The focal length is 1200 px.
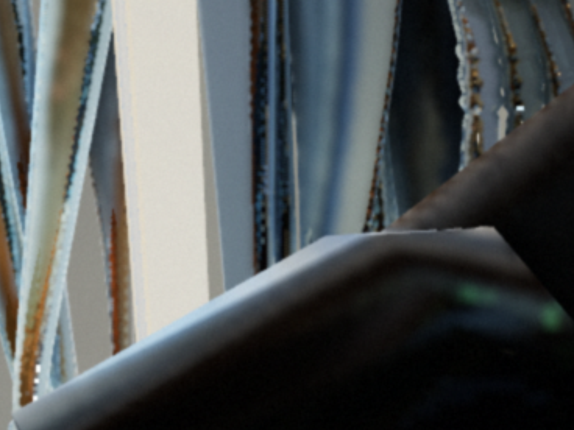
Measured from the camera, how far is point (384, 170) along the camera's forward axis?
177mm

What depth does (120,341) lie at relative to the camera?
20.0 cm

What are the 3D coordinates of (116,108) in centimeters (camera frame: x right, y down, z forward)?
(-2.7, -1.7, 18.6)

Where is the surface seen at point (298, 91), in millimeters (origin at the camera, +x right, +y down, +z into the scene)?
(2, -18, 173)

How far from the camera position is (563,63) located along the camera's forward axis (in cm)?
16.6

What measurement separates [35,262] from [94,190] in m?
0.016

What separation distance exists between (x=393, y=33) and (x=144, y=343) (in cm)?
13.5

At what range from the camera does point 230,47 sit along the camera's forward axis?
164 millimetres

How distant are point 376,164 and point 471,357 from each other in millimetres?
144

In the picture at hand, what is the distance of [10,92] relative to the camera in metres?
0.183

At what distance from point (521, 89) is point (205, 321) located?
0.467ft

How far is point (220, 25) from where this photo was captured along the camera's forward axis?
16.4cm

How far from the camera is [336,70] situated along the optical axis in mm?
167

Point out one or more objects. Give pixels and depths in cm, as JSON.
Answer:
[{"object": "cutlery", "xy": [342, 153], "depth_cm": 17.0}]

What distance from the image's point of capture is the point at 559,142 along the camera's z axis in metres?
0.029
